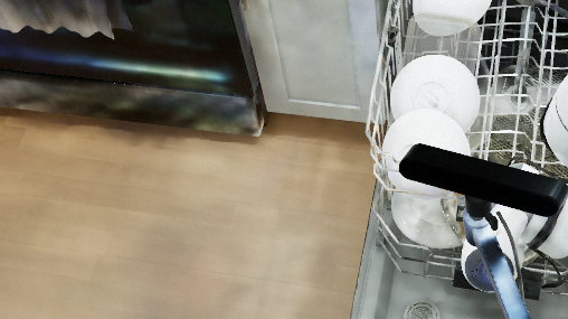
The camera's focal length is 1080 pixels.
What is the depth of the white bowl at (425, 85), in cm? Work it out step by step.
Real span ≈ 16.1 cm
Edges: (393, 82), (479, 99)
Apparent span = √((479 − 393)² + (99 − 82)²) = 88 px
Depth = focal length × real span ÷ apparent span = 1080 × 16.1 ÷ 88 = 197.6 cm
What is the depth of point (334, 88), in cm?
253.2
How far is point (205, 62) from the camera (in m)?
2.48
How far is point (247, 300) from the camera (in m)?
2.50
